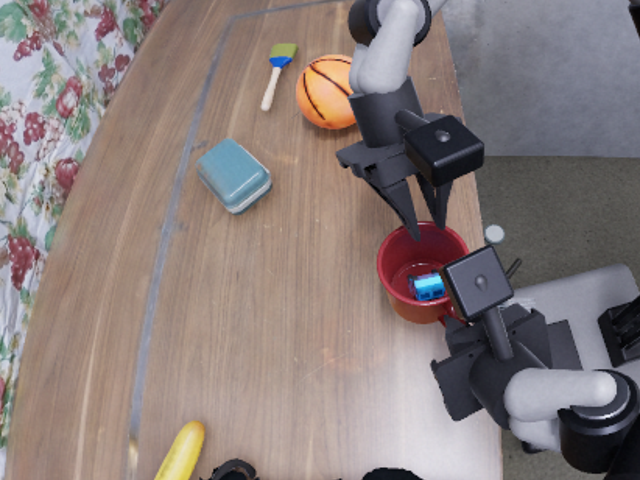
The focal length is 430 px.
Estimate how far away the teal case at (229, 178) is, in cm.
62.5
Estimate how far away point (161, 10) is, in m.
1.004
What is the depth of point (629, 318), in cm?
94.9
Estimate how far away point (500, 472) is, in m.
0.421
